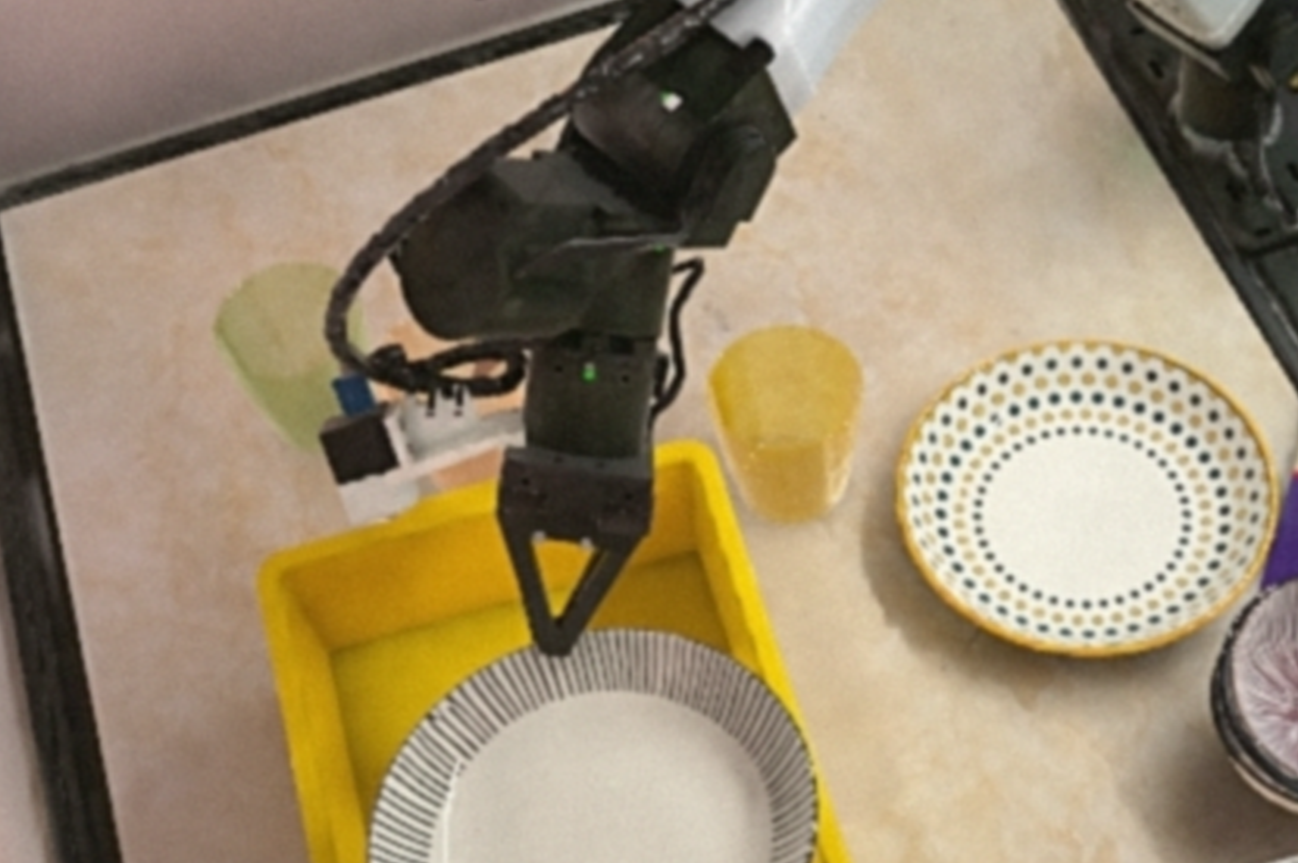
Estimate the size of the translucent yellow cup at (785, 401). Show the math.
Physical span ≈ 11.1 cm
Edges: (785, 325), (785, 525)
Span in the image = 525 − 325 = 200 px
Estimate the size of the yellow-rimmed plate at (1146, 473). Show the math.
Physical span ≈ 20.6 cm
Edges: (894, 498), (1279, 498)
Span in the image = 1279 − 894 = 385 px
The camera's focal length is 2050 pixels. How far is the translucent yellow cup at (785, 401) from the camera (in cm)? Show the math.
Depth = focal length × physical span / span in the image = 2050 × 11.1 / 200 = 113.8 cm
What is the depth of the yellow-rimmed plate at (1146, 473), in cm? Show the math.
Depth = focal length × physical span / span in the image = 2050 × 20.6 / 385 = 109.7 cm
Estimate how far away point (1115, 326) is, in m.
1.209
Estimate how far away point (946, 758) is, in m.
1.077
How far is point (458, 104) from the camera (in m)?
1.344
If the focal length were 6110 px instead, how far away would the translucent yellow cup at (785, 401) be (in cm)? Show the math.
Depth = focal length × physical span / span in the image = 6110 × 11.1 / 200 = 339.1 cm
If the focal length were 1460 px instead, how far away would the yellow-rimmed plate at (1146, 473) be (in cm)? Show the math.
Depth = focal length × physical span / span in the image = 1460 × 20.6 / 385 = 78.1 cm
